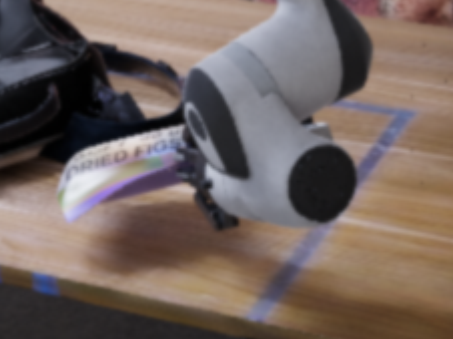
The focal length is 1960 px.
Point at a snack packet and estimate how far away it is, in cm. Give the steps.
Pixel: (85, 171)
Opposite edges: (113, 140), (132, 196)
Apparent span = √((132 − 113)² + (196 − 140)²) = 59 px
True span ≈ 6.2 cm
Depth = focal length × true span / apparent span = 1960 × 6.2 / 59 = 206.0 cm
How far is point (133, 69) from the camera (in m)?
2.476
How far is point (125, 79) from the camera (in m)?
2.489
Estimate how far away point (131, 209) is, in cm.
218.0
